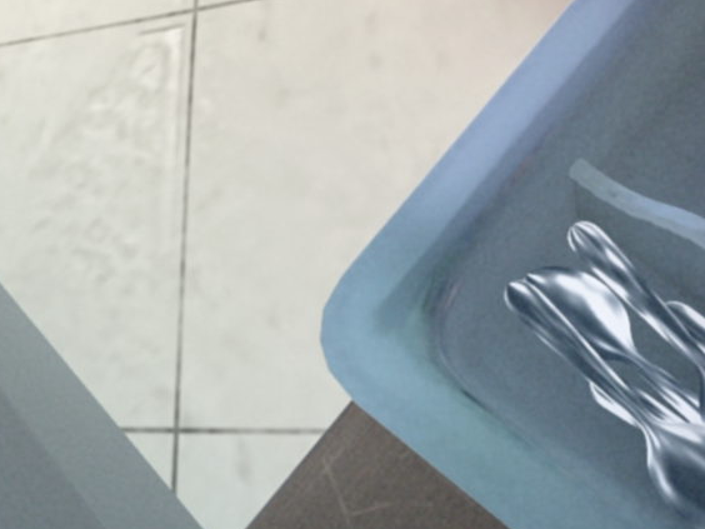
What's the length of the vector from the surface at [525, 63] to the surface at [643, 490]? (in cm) 19
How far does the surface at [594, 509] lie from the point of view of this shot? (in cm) 24
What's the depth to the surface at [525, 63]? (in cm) 28
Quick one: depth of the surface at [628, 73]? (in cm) 29
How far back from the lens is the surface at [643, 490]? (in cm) 30
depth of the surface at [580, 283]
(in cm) 34
